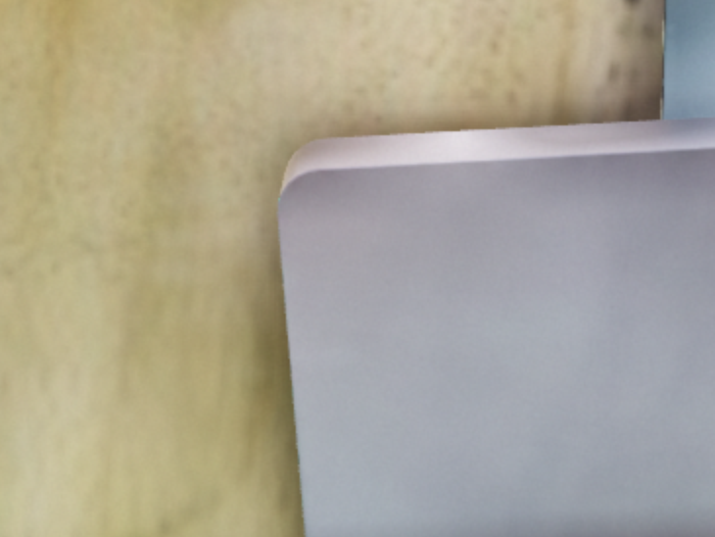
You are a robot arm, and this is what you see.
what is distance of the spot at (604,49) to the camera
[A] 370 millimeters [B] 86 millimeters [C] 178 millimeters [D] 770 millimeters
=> C
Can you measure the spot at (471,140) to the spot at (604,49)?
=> 16 millimeters
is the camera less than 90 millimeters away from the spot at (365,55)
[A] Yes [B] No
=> B
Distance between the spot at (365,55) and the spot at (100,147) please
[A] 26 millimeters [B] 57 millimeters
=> A
